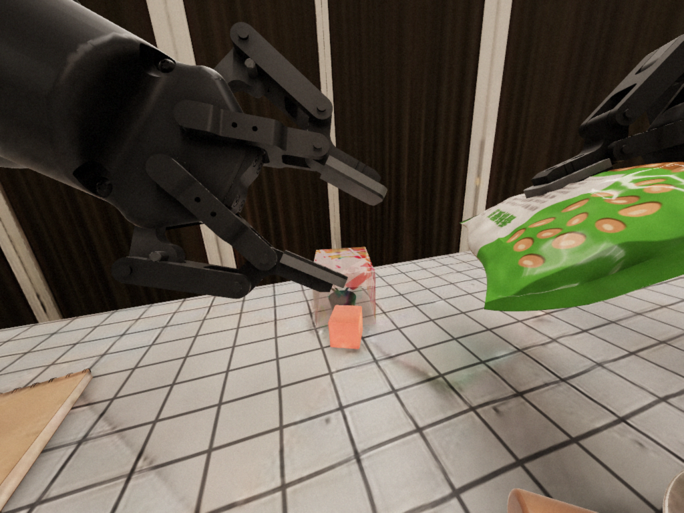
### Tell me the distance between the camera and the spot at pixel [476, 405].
roughly 188 mm

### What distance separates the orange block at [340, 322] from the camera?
roughly 251 mm

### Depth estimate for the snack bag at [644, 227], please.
roughly 81 mm

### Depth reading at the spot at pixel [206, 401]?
roughly 205 mm

